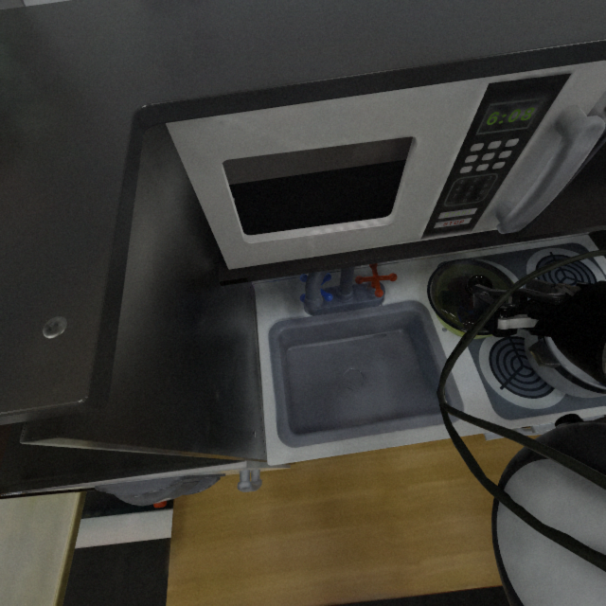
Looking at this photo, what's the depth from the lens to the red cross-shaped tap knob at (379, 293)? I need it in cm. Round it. 44 cm.
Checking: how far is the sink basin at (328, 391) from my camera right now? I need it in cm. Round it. 52 cm.
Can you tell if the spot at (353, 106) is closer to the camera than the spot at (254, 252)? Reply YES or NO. YES.
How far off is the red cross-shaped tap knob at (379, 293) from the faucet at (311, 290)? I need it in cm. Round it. 13 cm.
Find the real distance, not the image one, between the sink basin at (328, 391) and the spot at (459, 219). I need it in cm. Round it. 34 cm.
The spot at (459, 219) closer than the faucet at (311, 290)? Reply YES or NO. YES.
